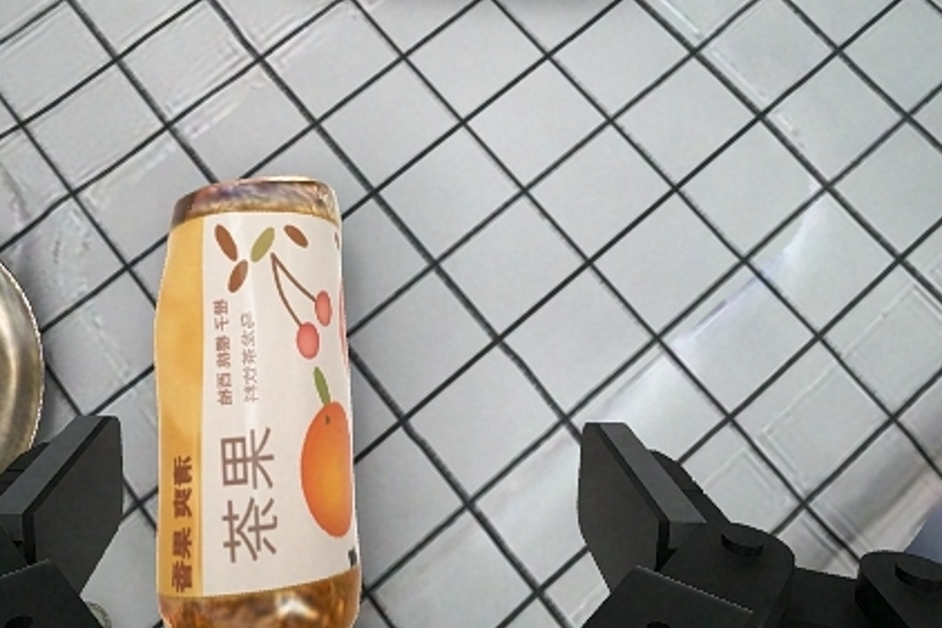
How do I get my jaws over to the fruit drink bottle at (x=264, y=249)? Need all three directions. [m] Reply in plain English. 0.029 m left, 0.022 m up and 0.097 m forward in the gripper frame.
